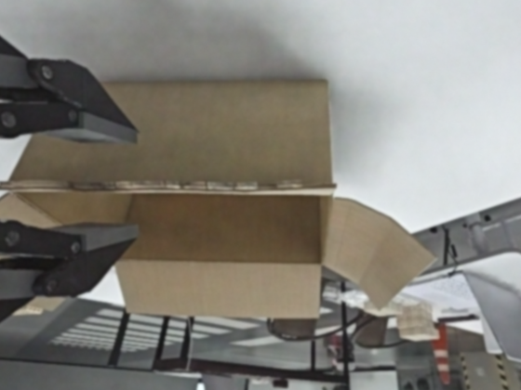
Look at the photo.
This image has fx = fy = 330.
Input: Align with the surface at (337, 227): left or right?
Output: To reach the surface at (337, 227), the hand has to go right.
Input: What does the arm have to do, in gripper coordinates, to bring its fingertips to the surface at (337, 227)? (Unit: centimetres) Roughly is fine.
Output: Using the gripper's own axes, the move from the fingertips to the surface at (337, 227) is 11 centimetres right, 3 centimetres down and 9 centimetres forward.
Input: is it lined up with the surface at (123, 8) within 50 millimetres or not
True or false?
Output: false
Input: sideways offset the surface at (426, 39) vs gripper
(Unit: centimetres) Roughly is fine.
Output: The sideways correction needed to align the end effector with the surface at (426, 39) is 17 centimetres right.
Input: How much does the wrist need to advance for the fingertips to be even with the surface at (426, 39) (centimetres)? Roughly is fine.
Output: Measured along the approach axis, the fingertips are short of the surface at (426, 39) by 8 centimetres.
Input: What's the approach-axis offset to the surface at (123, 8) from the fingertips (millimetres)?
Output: Along the tool axis, the surface at (123, 8) sits beyond the tool tip by 65 millimetres.
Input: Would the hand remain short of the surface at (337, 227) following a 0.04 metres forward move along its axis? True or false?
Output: true
